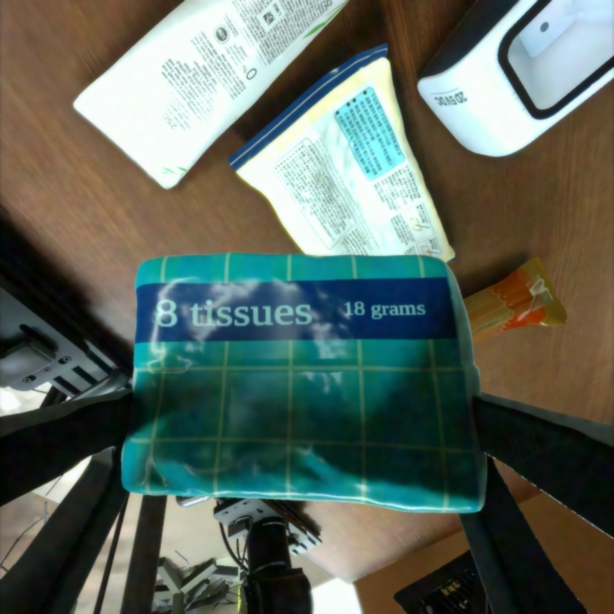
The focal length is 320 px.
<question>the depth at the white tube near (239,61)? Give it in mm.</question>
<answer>195</answer>
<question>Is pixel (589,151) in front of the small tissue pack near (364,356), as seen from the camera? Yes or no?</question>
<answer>no</answer>
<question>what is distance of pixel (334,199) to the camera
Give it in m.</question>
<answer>0.262</answer>
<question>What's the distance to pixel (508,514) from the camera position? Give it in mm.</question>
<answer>60</answer>
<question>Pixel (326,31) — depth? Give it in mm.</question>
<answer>228</answer>
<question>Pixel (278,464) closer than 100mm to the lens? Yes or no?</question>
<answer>yes</answer>
